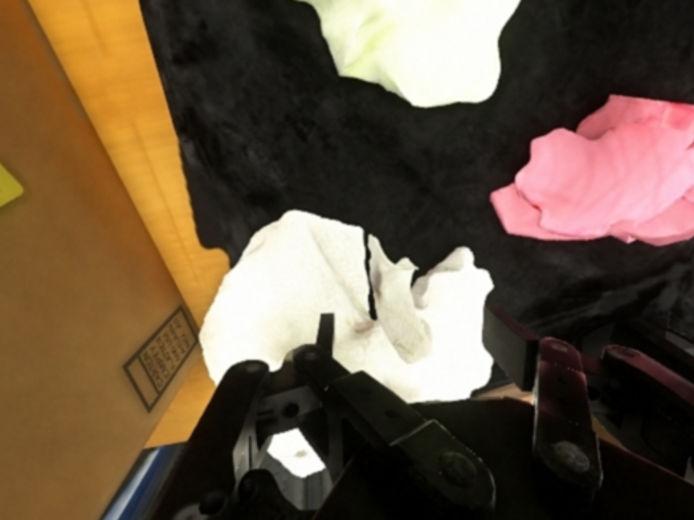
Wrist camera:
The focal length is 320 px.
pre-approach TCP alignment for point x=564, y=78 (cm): right: 13.2; up: 14.7
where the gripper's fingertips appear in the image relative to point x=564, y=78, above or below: below
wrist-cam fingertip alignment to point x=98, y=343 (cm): left: 17.7; down: 2.2
